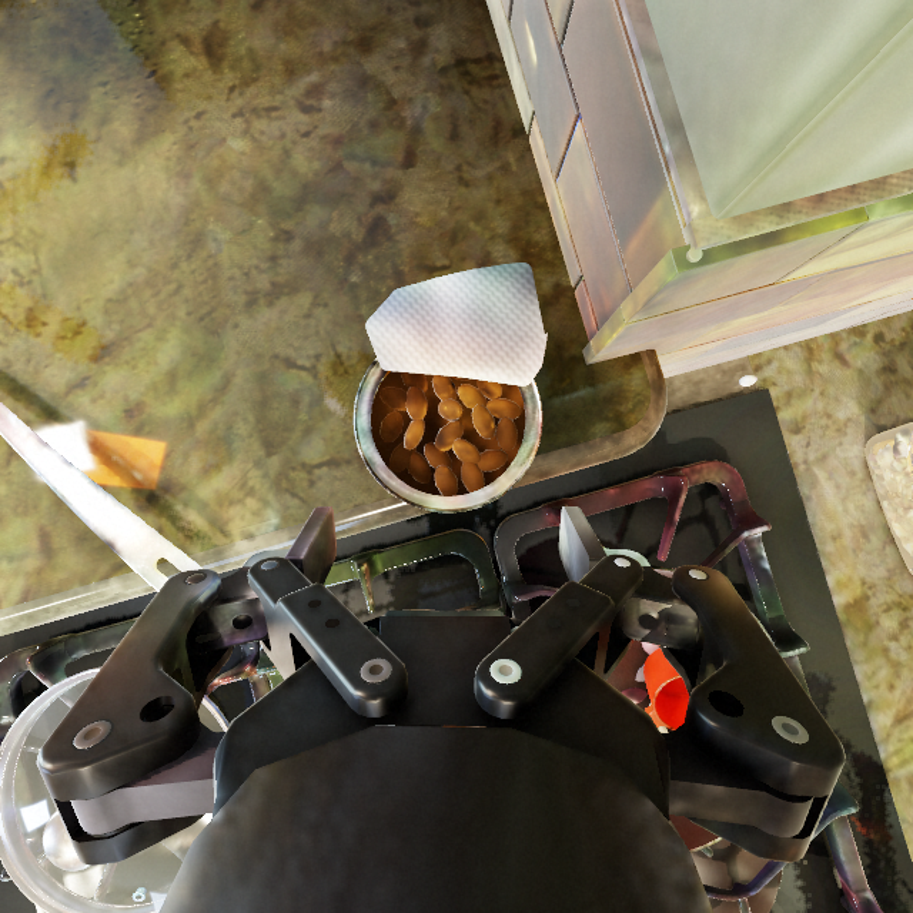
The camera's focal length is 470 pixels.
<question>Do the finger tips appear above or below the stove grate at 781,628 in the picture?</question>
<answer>Above.</answer>
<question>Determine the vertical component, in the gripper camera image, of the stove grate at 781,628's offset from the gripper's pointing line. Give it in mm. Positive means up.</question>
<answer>-189</answer>
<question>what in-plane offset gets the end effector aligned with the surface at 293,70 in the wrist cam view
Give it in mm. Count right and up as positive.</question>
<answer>[-96, 209]</answer>
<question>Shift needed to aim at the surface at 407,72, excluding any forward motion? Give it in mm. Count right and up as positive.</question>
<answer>[-27, 208]</answer>
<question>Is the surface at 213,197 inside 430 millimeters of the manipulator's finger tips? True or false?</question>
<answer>True.</answer>
